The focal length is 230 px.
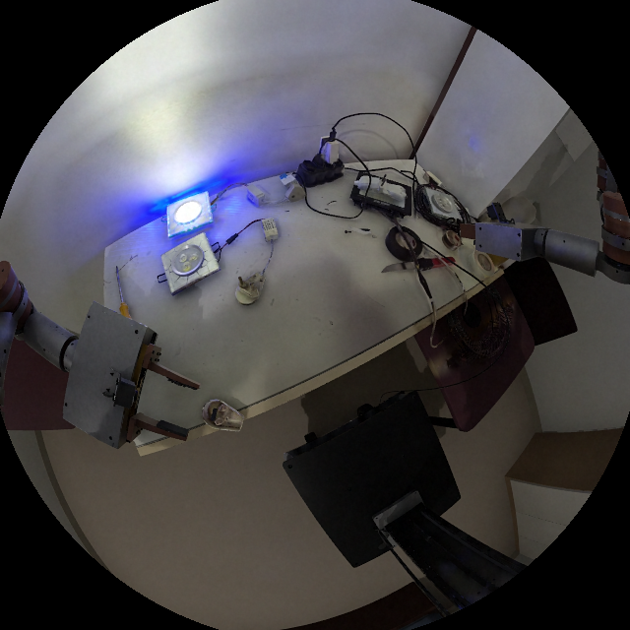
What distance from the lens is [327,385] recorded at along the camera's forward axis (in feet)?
3.282

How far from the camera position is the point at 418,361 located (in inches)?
42.80

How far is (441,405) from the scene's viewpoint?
1.023m

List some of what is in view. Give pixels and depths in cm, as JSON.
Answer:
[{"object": "black floodlight", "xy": [402, 210], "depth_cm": 36.6}, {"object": "coiled black cable", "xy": [431, 183], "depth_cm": 42.6}, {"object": "dark fan grille", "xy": [492, 336], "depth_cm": 61.0}, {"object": "unlit square spotlight", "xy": [196, 265], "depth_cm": 30.0}, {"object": "red handled knife", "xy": [430, 263], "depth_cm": 35.9}, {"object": "white tape roll", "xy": [481, 259], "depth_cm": 39.0}]

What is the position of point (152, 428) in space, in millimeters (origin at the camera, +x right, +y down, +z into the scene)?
(-174, 121, 176)

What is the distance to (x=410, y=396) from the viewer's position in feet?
2.096

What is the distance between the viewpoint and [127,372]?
0.568 ft

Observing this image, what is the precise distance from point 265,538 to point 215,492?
349mm

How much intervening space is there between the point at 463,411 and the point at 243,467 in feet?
2.995

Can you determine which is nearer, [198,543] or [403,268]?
[403,268]

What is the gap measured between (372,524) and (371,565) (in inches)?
29.95

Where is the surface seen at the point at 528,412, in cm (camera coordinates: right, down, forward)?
(160.7, 73.9, 105.3)

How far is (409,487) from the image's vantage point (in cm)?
53.8

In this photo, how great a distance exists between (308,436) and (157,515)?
3.297 ft

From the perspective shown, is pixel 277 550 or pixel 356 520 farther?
pixel 277 550

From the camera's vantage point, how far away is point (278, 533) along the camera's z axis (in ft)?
2.373

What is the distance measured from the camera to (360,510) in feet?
1.653

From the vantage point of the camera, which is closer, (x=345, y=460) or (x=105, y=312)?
(x=105, y=312)
